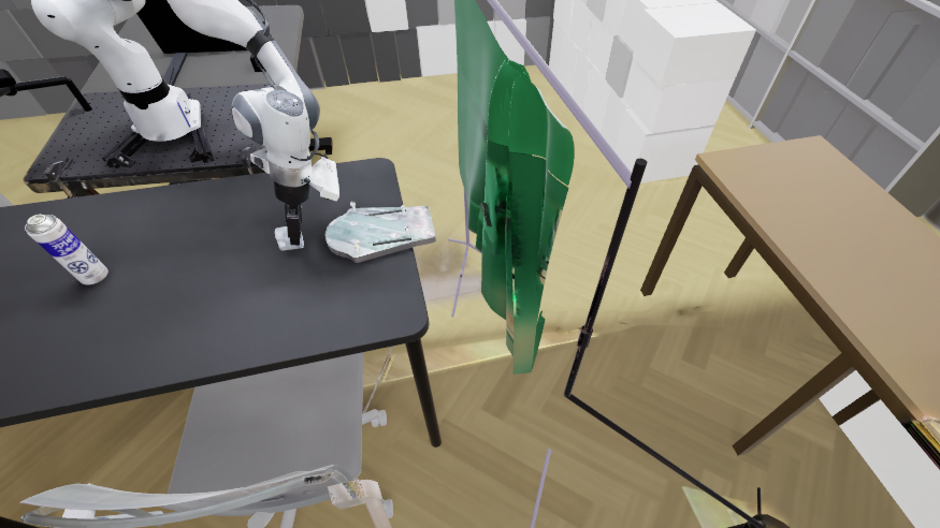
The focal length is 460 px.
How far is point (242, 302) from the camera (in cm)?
108.0
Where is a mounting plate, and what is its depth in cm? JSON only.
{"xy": [401, 230], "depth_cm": 120.9}
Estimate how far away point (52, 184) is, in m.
1.294
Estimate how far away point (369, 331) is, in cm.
104.4
